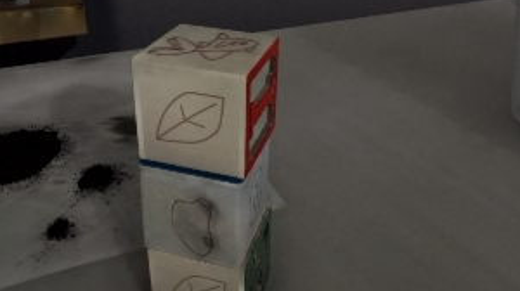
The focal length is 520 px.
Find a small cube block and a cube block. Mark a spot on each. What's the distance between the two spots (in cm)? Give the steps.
Small cube block: at (203, 284), depth ≈ 15.1 cm
Cube block: at (186, 222), depth ≈ 14.2 cm
Difference in the image plane ≈ 2.1 cm
Depth difference = 15.1 − 14.2 = 0.9 cm
Total distance = √(difference in the image plane² + depth difference²) = √(2.1² + 0.9²) = 2.3 cm
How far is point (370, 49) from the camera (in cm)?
38.4
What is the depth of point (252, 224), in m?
0.151
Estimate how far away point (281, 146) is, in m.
0.259
